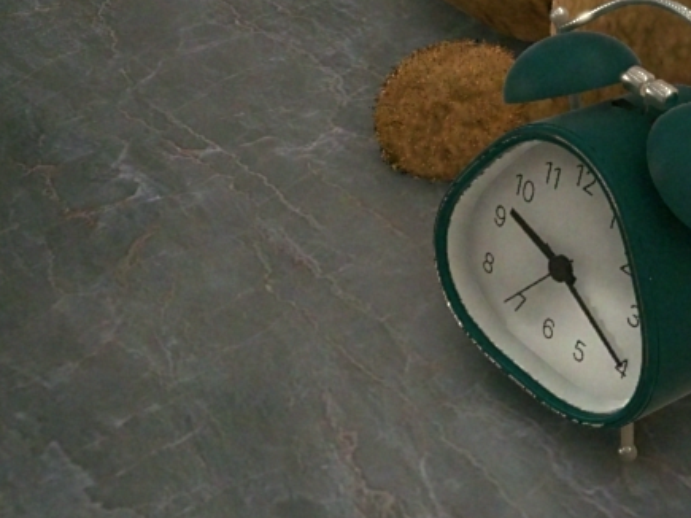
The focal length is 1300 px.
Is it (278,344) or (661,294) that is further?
(278,344)

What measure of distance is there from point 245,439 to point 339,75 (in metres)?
0.183

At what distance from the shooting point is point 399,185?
44.2cm

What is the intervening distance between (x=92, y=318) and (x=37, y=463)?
0.057m

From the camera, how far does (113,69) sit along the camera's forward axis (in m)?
0.499

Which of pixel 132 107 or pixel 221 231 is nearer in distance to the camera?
pixel 221 231

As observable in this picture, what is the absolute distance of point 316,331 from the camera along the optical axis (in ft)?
1.273

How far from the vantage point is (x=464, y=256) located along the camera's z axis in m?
0.371

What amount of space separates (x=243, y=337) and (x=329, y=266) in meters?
0.041

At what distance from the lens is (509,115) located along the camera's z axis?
0.434 metres

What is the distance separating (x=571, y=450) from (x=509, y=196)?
71mm

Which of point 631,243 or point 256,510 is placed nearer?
point 631,243

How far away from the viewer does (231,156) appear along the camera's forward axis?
455 mm

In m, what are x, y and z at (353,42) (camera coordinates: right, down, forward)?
(0.003, -0.085, 0.512)

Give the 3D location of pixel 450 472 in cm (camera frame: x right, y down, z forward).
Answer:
(2.8, 5.7, 34.6)

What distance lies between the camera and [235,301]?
1.308 ft

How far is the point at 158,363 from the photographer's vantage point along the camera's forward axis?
1.244 ft

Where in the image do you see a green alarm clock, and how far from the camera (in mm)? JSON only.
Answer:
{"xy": [640, 285], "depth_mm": 306}
